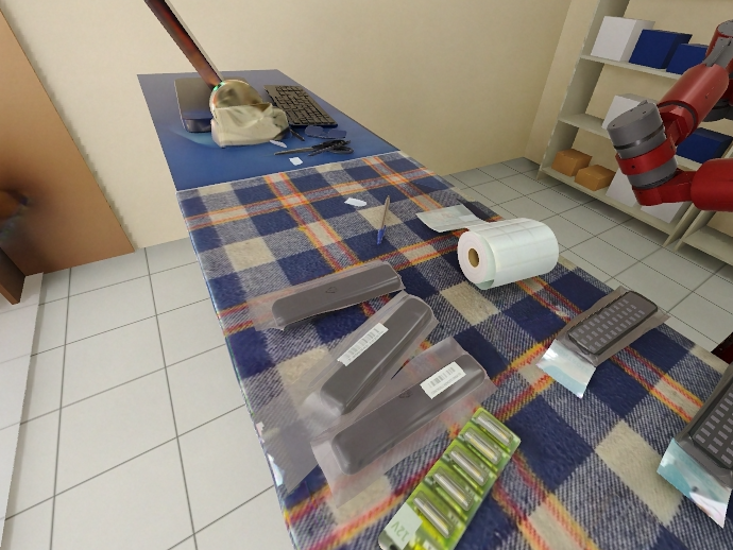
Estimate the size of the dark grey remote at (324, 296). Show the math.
Actual size ≈ 19.3 cm
Opposite edges: (251, 319), (399, 274)
Size in pixels = √((399 - 251)² + (319 - 274)²) = 155 px
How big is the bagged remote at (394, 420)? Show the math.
Actual size ≈ 18.3 cm
Opposite edges: (325, 475), (474, 359)
Size in pixels = √((474 - 325)² + (475 - 359)²) = 189 px
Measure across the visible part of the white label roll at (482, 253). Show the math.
Actual size ≈ 9.4 cm
Opposite edges: (476, 285), (489, 223)
Size in pixels = √((489 - 476)² + (285 - 223)²) = 63 px
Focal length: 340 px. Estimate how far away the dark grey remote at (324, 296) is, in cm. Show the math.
Distance from the camera = focal length × actual size / size in pixels = 340 × 19.3 / 155 = 42.3 cm
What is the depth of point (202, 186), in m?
0.663
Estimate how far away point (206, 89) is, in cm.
104.3
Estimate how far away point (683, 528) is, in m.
0.288
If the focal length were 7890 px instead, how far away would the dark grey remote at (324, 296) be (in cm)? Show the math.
Distance from the camera = focal length × actual size / size in pixels = 7890 × 19.3 / 155 = 982.4 cm
